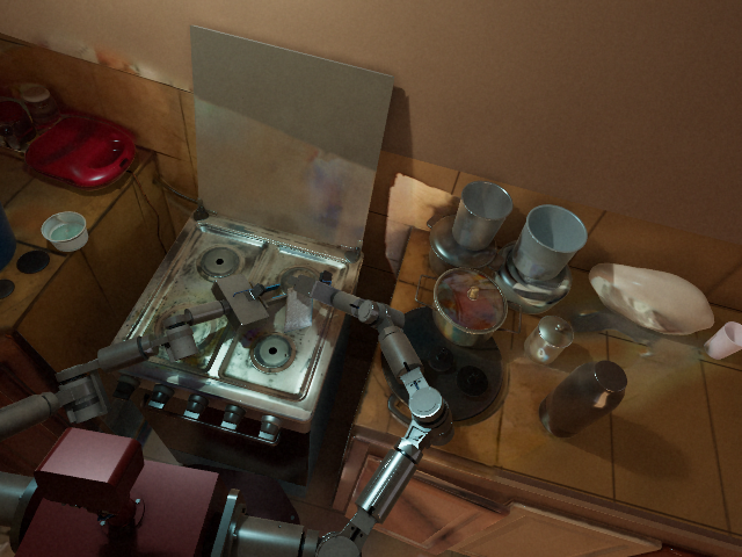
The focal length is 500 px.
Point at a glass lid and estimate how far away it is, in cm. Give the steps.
Position in the image: (473, 288)
Edge pixels: (444, 273), (497, 326)
Size in pixels = sqrt((497 - 444)^2 + (326 - 273)^2) = 75 px
True size ≈ 19.0 cm
Depth = focal length * true size / size in pixels = 500 * 19.0 / 75 = 126.7 cm
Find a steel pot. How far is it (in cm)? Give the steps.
Position in the image: (542, 231)
Edge pixels: (519, 270), (571, 212)
Size in pixels = sqrt((571 - 519)^2 + (270 - 212)^2) = 78 px
True size ≈ 20.2 cm
Depth = focal length * true size / size in pixels = 500 * 20.2 / 78 = 129.5 cm
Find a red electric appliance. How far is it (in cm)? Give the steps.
Position in the image: (59, 152)
Edge pixels: (39, 136), (127, 169)
Size in pixels = sqrt((127 - 39)^2 + (169 - 136)^2) = 94 px
True size ≈ 26.3 cm
Depth = focal length * true size / size in pixels = 500 * 26.3 / 94 = 139.9 cm
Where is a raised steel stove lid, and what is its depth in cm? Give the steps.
Position in the image: (292, 140)
Edge pixels: (195, 118), (377, 164)
Size in pixels = sqrt((377 - 195)^2 + (164 - 118)^2) = 188 px
True size ≈ 50.5 cm
Depth = focal length * true size / size in pixels = 500 * 50.5 / 188 = 134.3 cm
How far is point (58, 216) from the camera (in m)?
1.33
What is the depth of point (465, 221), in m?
1.29
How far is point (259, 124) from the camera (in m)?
1.30
